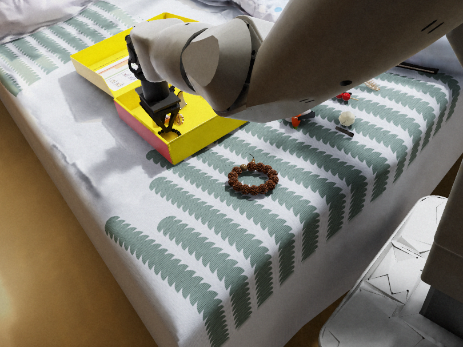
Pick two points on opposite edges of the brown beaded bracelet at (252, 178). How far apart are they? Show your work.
Actual size ≈ 9.2 cm
Edge pixels: (234, 166), (270, 190)
Apparent size = √((270 − 234)² + (190 − 166)²) = 43 px
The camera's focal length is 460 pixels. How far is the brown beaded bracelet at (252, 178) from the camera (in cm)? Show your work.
Depth = focal length × actual size / apparent size = 460 × 9.2 / 43 = 98.4 cm
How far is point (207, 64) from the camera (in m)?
0.52
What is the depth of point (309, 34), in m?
0.37
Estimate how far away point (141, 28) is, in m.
0.83
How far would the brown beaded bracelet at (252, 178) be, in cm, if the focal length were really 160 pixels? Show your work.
Depth = focal length × actual size / apparent size = 160 × 9.2 / 43 = 34.2 cm
